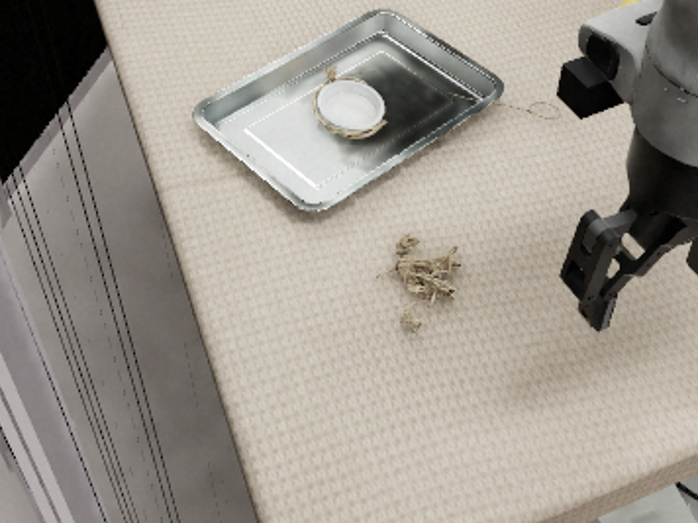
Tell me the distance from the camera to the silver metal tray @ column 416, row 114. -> 98.5 cm
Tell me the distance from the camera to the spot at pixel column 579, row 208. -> 90.8 cm
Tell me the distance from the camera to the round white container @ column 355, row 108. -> 98.3 cm
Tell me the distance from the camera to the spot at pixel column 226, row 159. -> 94.7 cm
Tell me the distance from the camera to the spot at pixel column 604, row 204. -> 91.1 cm
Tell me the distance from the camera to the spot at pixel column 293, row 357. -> 80.7 cm
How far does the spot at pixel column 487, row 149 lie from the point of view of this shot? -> 95.6 cm
